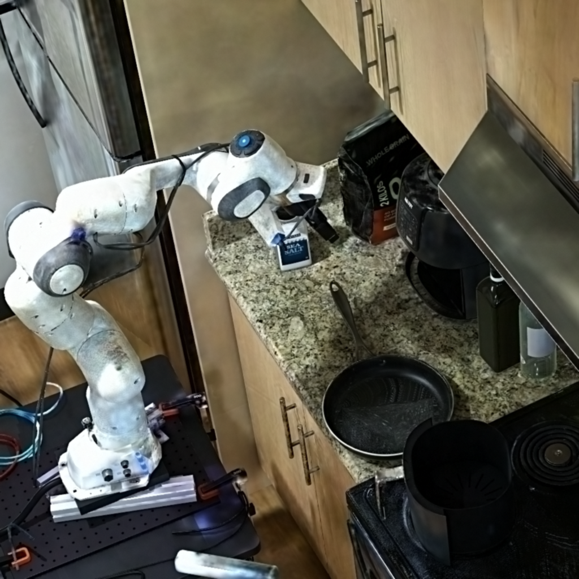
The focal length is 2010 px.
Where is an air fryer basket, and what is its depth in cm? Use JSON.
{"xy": [432, 528], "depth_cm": 379.4}
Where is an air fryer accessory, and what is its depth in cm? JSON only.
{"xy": [467, 500], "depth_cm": 392.4}
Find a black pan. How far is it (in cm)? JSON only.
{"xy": [358, 420], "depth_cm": 419.7}
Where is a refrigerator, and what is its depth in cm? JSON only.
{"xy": [99, 78], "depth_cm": 418.7}
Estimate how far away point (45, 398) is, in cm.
448.9
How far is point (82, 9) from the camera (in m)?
4.055
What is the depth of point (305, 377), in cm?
429.7
